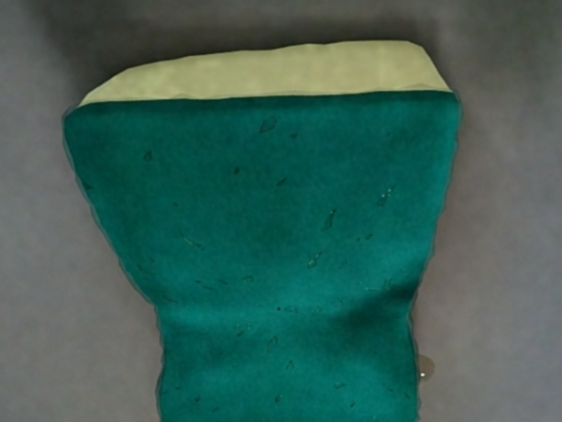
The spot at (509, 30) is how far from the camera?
Roughly 11.1 centimeters from the viewpoint.

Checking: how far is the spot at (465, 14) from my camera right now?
The spot at (465, 14) sits about 10.9 centimeters away.

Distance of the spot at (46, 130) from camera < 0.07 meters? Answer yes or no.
no

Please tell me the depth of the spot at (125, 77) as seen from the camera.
Looks like 11.0 centimeters.

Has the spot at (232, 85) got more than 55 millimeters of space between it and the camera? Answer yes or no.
yes

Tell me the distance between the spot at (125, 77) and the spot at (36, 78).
They're about 2.4 centimeters apart.

